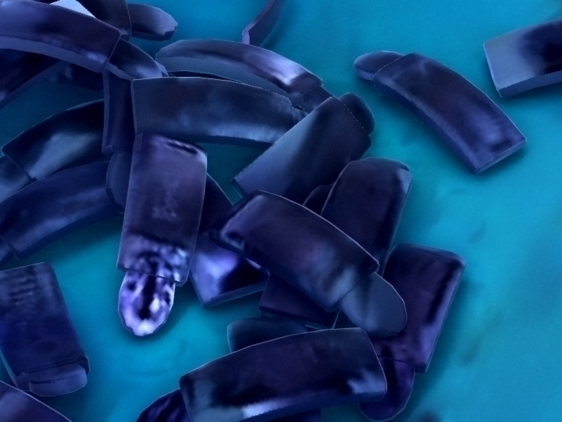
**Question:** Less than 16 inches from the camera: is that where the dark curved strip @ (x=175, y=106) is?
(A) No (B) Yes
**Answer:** A

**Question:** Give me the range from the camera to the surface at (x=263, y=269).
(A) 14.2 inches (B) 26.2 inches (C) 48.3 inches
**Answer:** B

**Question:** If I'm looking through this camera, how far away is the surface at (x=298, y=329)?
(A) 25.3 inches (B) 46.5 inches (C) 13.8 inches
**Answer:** A

